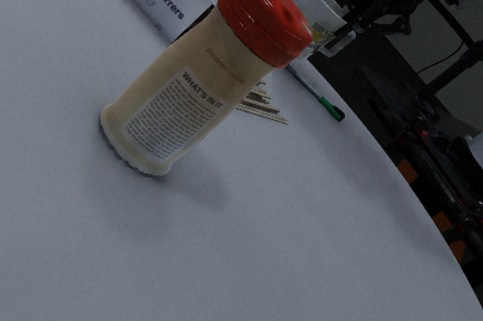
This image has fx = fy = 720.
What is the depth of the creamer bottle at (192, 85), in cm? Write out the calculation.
Physical size: about 13.5 cm
Endpoints: (119, 154), (242, 40)
Size in pixels = sqrt((242 - 119)^2 + (154 - 40)^2) = 168 px
Distance = focal length * physical size / size in pixels = 720 * 13.5 / 168 = 57.9 cm
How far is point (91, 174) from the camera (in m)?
0.523
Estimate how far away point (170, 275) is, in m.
0.516
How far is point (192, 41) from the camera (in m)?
0.549
